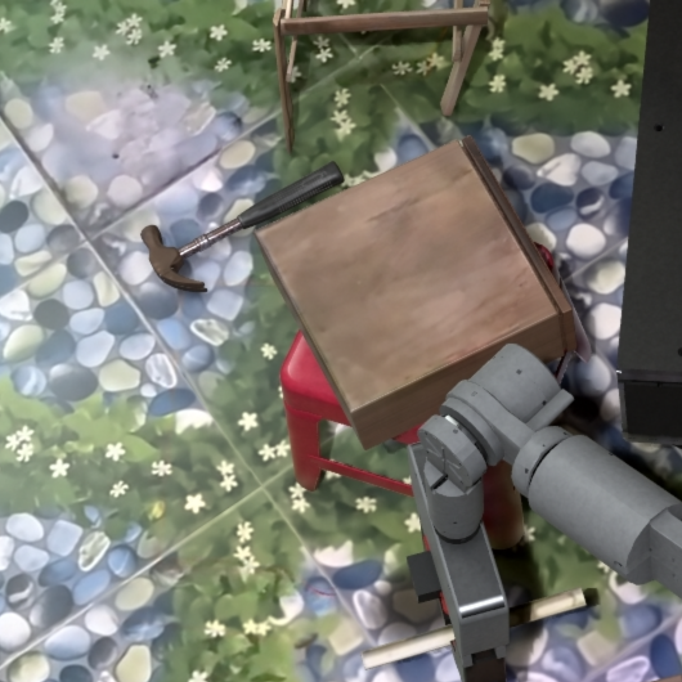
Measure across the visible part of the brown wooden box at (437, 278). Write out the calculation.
True size ≈ 24.5 cm
Edge pixels: (306, 342), (529, 235)
Size in pixels = √((529 − 306)² + (342 − 235)²) = 247 px
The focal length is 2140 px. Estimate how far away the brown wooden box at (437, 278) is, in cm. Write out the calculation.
Distance from the camera = focal length × true size ÷ size in pixels = 2140 × 24.5 ÷ 247 = 212.3 cm
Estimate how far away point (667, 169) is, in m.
2.06
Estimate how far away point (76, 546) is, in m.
2.50
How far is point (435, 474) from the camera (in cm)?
176.9
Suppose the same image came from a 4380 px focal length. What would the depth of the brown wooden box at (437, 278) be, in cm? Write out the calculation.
Distance from the camera = focal length × true size ÷ size in pixels = 4380 × 24.5 ÷ 247 = 434.5 cm
